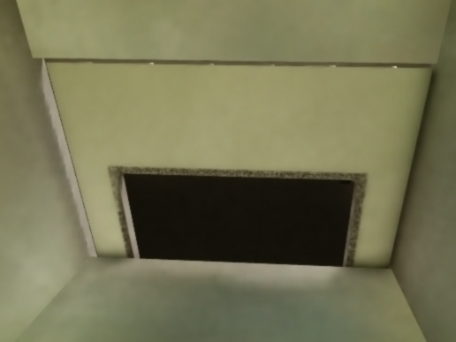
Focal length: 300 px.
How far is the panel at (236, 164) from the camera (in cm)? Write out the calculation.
True span ≈ 29.7 cm
Edges: (72, 162), (410, 167)
Span in pixels = √((410 − 72)² + (167 − 162)²) = 338 px
Distance from the camera = focal length × true span ÷ span in pixels = 300 × 29.7 ÷ 338 = 26.4 cm
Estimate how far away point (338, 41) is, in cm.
21.9
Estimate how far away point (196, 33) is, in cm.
22.2
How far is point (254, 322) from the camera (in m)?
0.239
